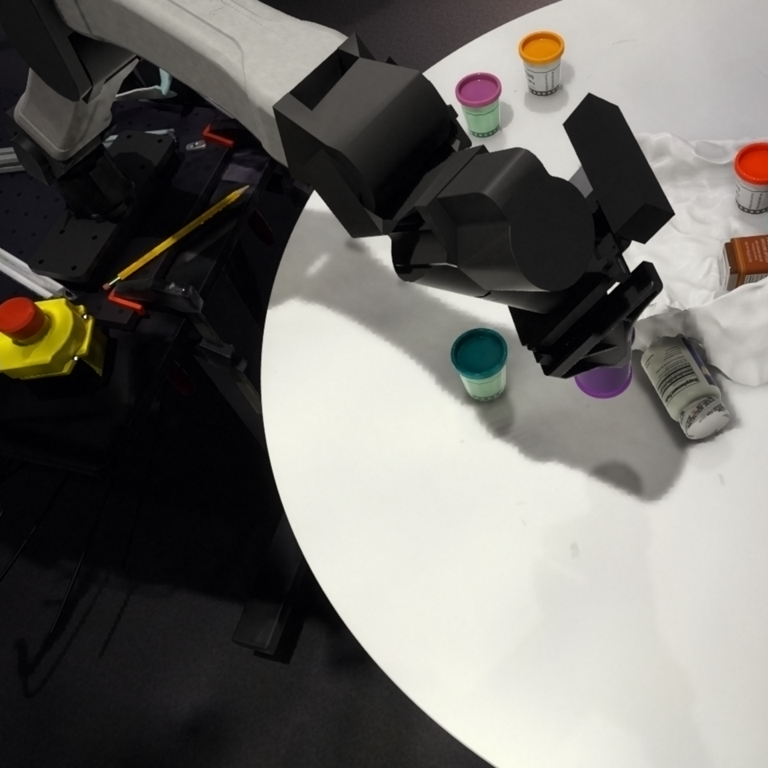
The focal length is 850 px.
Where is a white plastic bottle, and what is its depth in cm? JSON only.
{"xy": [670, 370], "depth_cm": 72.3}
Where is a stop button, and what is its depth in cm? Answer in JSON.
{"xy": [50, 359], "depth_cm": 75.5}
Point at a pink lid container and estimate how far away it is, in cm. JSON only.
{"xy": [482, 119], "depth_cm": 93.5}
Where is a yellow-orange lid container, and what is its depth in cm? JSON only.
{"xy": [541, 80], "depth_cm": 96.3}
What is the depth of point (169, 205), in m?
0.92
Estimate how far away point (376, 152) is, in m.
0.43
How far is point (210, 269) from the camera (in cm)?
88.6
